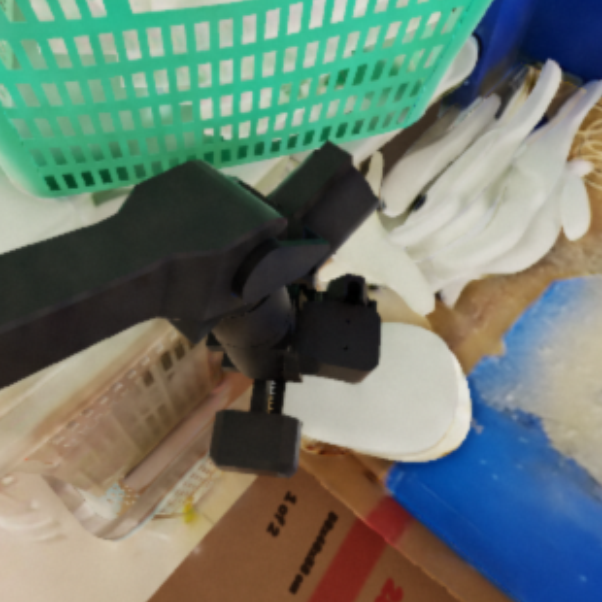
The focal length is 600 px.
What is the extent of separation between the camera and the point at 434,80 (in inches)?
18.34

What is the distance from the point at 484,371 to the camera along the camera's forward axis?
21.69 inches

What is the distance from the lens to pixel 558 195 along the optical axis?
23.39 inches

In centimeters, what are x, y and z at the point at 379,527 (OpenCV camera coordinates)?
(6.1, 18.2, 49.4)

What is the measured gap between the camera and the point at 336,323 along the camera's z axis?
423mm

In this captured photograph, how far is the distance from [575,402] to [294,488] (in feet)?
0.863

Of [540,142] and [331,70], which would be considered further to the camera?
[540,142]

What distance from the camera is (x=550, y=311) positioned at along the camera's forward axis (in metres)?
0.576

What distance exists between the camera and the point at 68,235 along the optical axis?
9.74 inches

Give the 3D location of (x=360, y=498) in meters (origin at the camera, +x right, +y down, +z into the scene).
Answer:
(0.047, 0.163, 0.504)

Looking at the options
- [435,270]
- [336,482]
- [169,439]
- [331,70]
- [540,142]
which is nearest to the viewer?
[331,70]

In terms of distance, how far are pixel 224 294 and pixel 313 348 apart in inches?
5.23

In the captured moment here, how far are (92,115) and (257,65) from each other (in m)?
0.111

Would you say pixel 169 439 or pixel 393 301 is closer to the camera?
pixel 393 301

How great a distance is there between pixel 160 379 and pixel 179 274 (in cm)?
41.7

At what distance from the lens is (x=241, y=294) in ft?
0.956

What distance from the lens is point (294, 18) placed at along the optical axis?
368 millimetres
